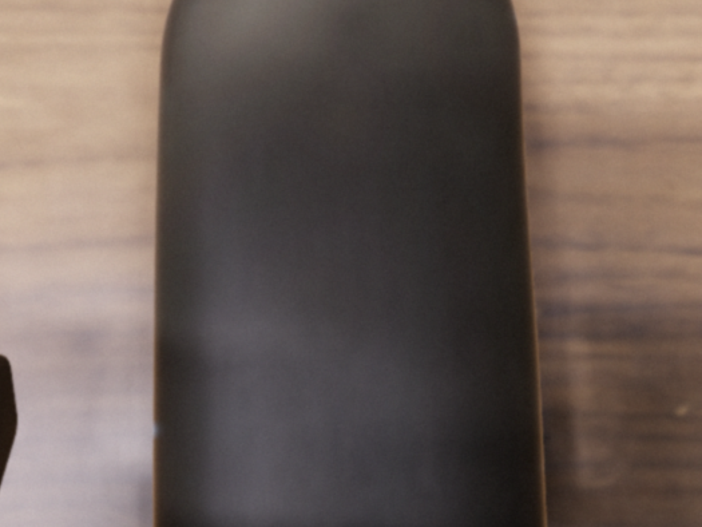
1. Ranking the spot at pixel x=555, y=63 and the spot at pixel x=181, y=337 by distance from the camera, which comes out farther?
The spot at pixel x=555, y=63.
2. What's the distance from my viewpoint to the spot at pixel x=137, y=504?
16.2 centimetres.
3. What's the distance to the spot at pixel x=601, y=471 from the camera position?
16.7 centimetres.
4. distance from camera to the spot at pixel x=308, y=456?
12.9 centimetres.
